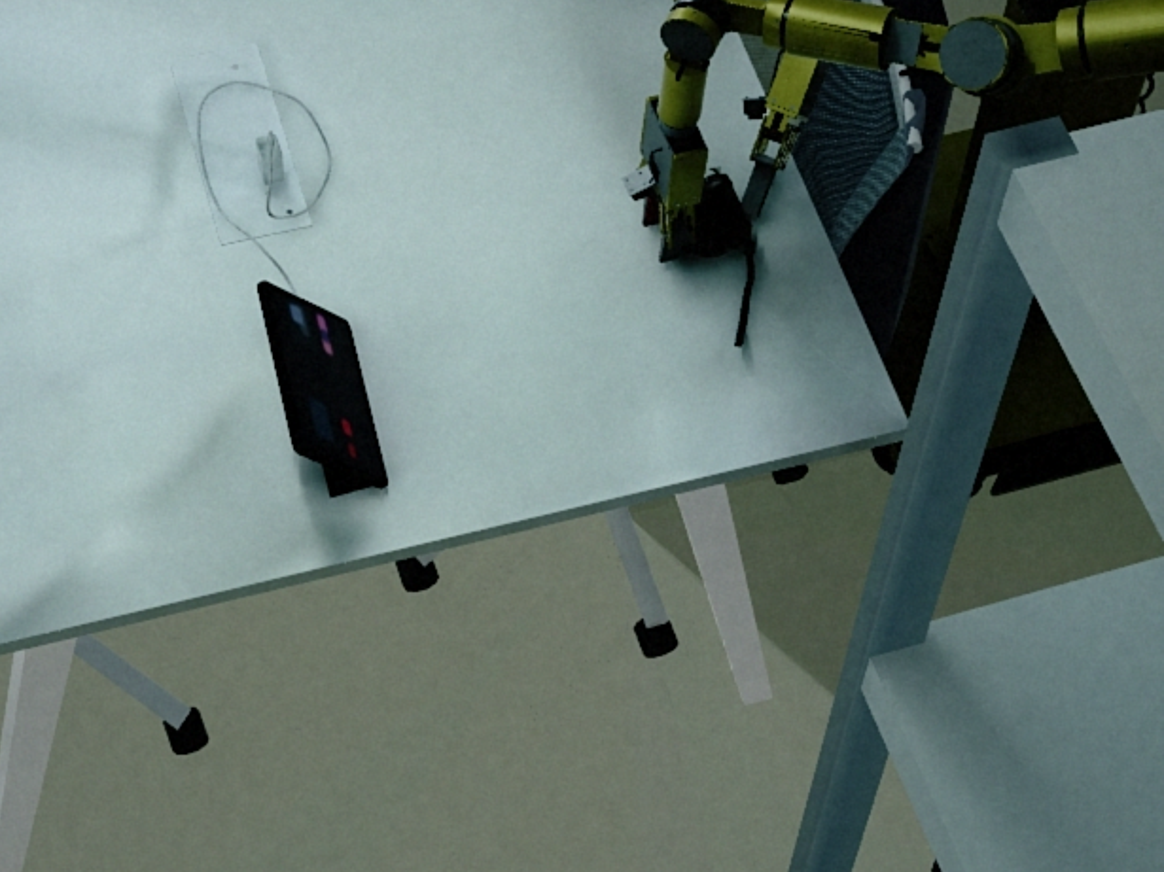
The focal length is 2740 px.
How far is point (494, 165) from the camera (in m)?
3.251
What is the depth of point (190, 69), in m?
3.328
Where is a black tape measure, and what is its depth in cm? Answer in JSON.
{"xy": [725, 218], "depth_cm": 315.6}
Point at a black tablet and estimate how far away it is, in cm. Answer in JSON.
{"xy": [313, 347], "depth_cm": 302.7}
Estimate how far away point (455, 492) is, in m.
3.005
